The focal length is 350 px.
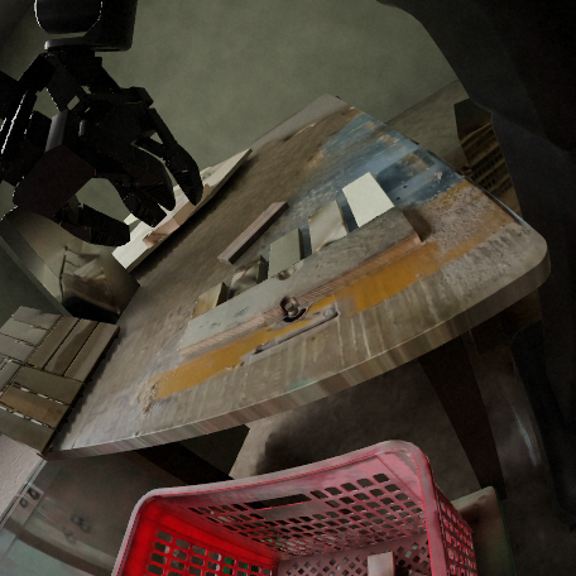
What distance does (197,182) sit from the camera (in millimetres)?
389

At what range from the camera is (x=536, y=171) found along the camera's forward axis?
11.26 inches

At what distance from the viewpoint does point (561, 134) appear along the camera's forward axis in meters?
0.20

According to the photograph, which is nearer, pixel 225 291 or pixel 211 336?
pixel 211 336

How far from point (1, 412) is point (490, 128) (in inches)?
63.70

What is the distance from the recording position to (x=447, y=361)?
1.152 ft

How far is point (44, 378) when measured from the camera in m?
0.50

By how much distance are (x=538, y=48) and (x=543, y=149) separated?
0.378 ft

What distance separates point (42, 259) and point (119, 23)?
1.607ft

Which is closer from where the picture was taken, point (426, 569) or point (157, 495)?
point (157, 495)

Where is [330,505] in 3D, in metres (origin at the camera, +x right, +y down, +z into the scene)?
(0.067, 0.299, 0.424)

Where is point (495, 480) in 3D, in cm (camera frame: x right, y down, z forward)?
(43.3, 40.3, 57.5)

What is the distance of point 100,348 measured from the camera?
0.57m

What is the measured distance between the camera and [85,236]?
31.5 cm

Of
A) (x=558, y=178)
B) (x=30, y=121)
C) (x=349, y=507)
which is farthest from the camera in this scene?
(x=349, y=507)

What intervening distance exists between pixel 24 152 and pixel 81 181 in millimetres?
55

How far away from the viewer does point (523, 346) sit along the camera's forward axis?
701 millimetres

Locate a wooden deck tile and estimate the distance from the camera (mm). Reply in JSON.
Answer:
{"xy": [51, 358], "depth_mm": 545}

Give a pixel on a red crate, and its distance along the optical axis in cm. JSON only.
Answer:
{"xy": [403, 464], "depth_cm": 35.1}
